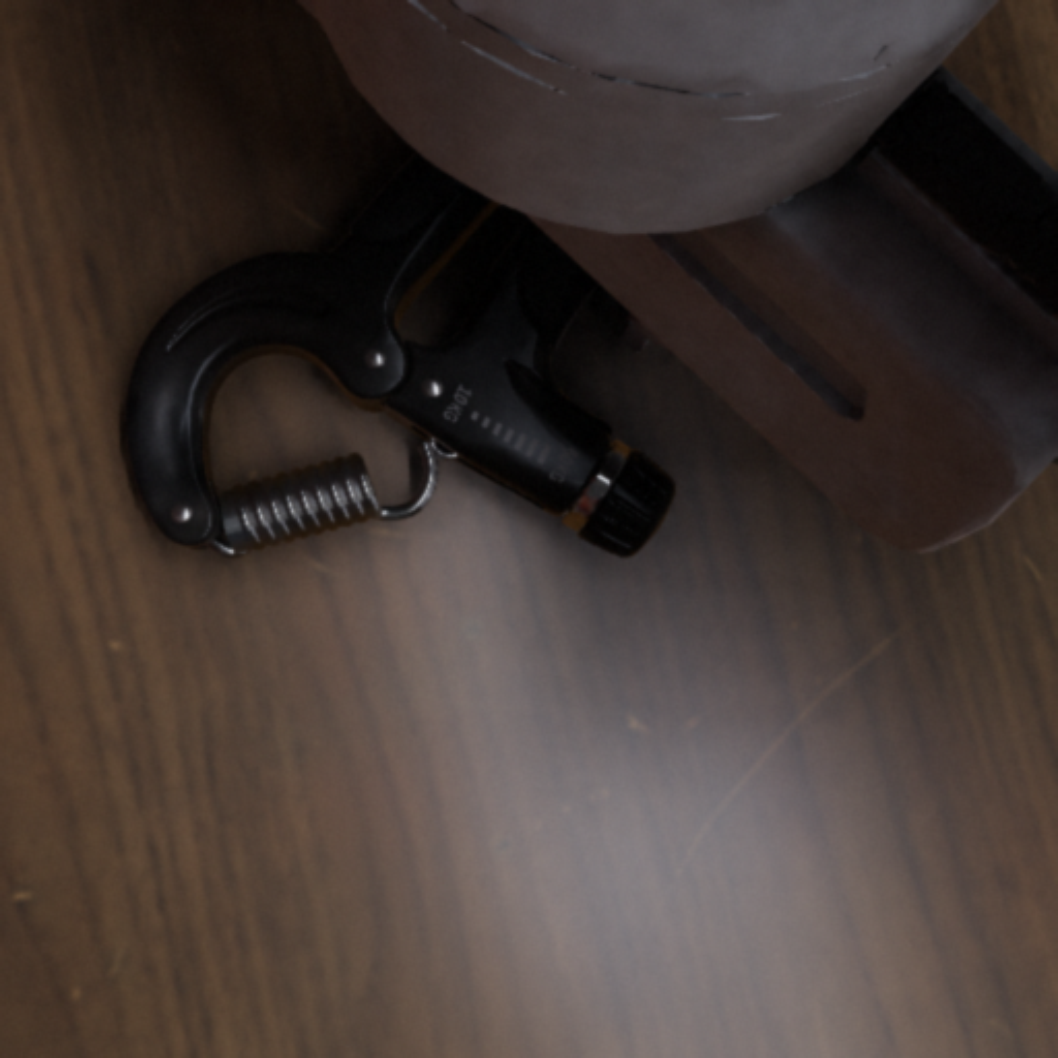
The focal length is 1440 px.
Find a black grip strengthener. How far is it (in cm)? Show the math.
Position in the image: (366, 284)
Endpoints: (399, 169), (401, 520)
Size in the image = √((401 − 399)² + (520 − 169)²) = 351 px
True size ≈ 7.1 cm
Depth = focal length × true size / size in the image = 1440 × 7.1 / 351 = 29.1 cm
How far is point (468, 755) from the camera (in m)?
0.300
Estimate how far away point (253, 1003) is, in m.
0.291
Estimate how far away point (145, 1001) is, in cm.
28.9
